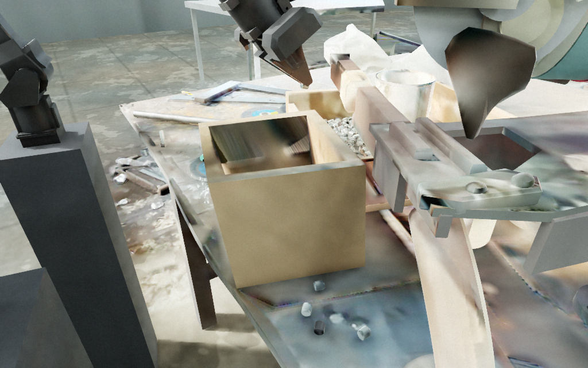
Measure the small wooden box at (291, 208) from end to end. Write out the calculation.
Physical size ~ 18.9 cm
Opposite edges: (277, 113), (302, 277)
Apparent size = sqrt((302 - 277)**2 + (277 - 113)**2) = 166 px
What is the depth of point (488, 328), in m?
0.221
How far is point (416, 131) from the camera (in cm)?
28.7
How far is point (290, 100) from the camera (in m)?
0.707
